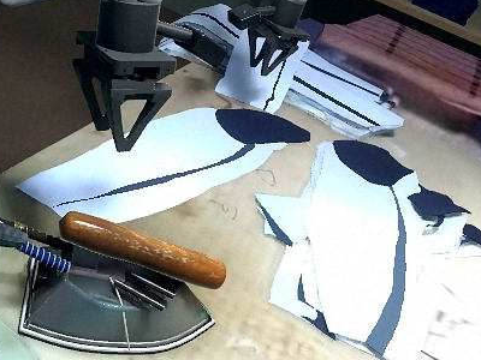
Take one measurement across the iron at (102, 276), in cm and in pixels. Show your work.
Physical span ≈ 12.6 cm
Edge pixels: (85, 351), (115, 223)
Span in pixels = √((115 − 85)² + (351 − 223)²) = 131 px
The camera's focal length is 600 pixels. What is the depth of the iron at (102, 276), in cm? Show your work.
Depth = focal length × physical span ÷ span in pixels = 600 × 12.6 ÷ 131 = 57.7 cm
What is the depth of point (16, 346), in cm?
55.5
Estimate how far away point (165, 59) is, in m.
0.555
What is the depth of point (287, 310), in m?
0.721
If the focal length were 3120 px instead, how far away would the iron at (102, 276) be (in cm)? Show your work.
Depth = focal length × physical span ÷ span in pixels = 3120 × 12.6 ÷ 131 = 300.1 cm
